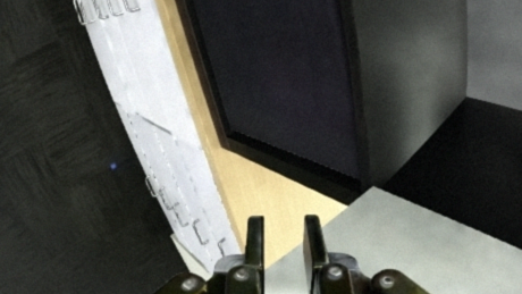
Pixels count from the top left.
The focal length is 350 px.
1. In this picture, the surface at 400,126 is left of the gripper or right?
right
2. Does reaching the surface at 413,124 mean moving the hand left or right?
right
3. What's the distance to the surface at 400,126 from the camera position?
~470 millimetres
